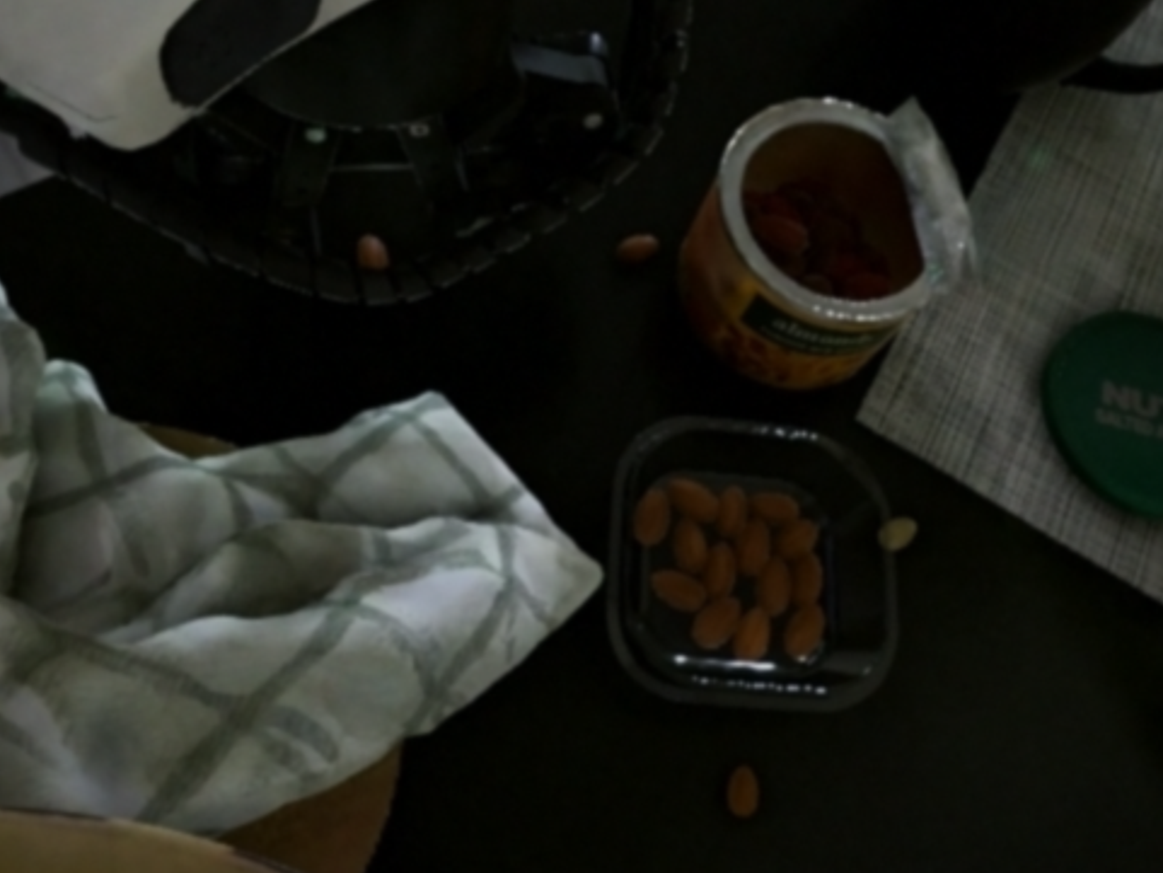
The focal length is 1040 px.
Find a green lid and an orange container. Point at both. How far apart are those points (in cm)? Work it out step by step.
Green lid: pixel (1120, 373), depth ≈ 40.7 cm
Orange container: pixel (767, 153), depth ≈ 38.7 cm
Offset in the image plane ≈ 16.4 cm
Depth offset = 40.7 - 38.7 = 2.0 cm
Total distance = sqrt(offset in the image plane^2 + depth offset^2) = sqrt(16.4^2 + 2.0^2) = 16.5 cm
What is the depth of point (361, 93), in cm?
22.1
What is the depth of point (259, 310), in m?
0.362
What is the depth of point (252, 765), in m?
0.228
